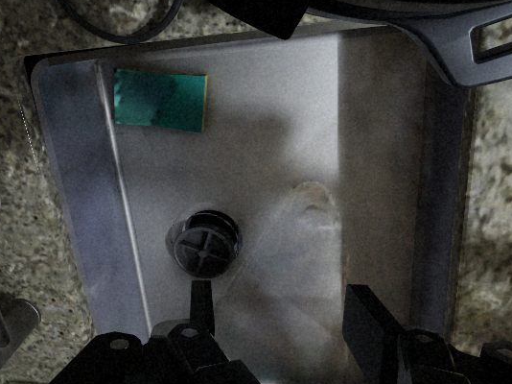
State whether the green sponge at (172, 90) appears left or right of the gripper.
left

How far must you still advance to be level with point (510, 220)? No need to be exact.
20 centimetres

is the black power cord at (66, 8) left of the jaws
yes

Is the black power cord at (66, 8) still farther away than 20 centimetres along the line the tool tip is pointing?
yes

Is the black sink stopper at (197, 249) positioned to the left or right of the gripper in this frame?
left

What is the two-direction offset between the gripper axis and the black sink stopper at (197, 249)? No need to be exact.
left: 3 centimetres, down: 12 centimetres

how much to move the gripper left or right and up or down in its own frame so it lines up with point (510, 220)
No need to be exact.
right: 24 centimetres, down: 2 centimetres

